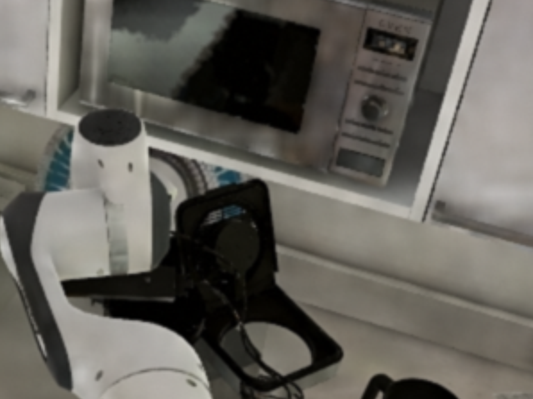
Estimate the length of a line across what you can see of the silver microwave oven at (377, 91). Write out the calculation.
Actual size ≈ 8.3 cm
Endpoints: (349, 84), (409, 100)
Size in the image = √((409 - 349)² + (100 - 84)²) = 62 px
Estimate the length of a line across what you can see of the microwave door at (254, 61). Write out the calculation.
Actual size ≈ 38.8 cm
Endpoints: (84, 19), (348, 85)
Size in the image = √((348 - 84)² + (85 - 19)²) = 272 px
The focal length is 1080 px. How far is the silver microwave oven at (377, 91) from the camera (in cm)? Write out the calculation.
Depth = focal length · actual size / size in the image = 1080 · 8.3 / 62 = 144.6 cm
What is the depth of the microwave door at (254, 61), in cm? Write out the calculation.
Depth = focal length · actual size / size in the image = 1080 · 38.8 / 272 = 154.1 cm
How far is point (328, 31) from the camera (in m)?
1.426
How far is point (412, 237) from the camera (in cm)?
200.1
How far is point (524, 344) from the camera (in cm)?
201.9
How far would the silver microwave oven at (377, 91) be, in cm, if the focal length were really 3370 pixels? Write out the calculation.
Depth = focal length · actual size / size in the image = 3370 · 8.3 / 62 = 451.1 cm
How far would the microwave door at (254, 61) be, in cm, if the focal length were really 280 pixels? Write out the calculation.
Depth = focal length · actual size / size in the image = 280 · 38.8 / 272 = 39.9 cm
